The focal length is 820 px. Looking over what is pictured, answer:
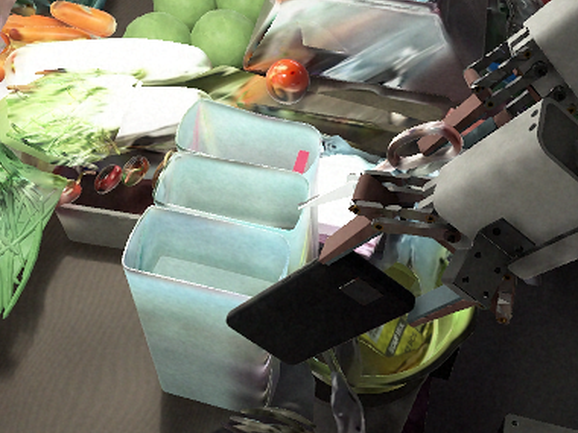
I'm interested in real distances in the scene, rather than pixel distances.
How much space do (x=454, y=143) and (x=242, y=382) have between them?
395 millimetres

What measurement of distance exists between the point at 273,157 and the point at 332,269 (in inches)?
16.69

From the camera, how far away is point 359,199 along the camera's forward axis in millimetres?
497

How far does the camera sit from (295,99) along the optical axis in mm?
1127

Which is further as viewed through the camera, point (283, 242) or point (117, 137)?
point (117, 137)

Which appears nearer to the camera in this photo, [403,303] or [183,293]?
[403,303]

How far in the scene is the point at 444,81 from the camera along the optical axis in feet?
3.678

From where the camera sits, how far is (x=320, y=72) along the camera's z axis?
1.153 meters

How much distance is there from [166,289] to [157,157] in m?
0.356

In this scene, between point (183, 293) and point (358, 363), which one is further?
point (358, 363)

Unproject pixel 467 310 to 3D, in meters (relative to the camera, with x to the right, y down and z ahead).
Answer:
(0.240, 0.126, 1.098)

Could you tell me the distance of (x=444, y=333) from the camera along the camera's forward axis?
43.89 inches

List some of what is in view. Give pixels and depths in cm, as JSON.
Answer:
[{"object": "black smartphone", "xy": [330, 295], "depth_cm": 59.5}, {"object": "red tomato", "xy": [289, 73], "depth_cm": 110.9}]

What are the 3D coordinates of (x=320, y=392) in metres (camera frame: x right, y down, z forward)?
(0.043, 0.241, 1.123)

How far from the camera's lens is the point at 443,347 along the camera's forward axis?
106.1 cm

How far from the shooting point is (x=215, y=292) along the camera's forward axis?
2.552ft

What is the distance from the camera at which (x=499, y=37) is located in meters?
1.278

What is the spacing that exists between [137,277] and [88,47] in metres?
0.496
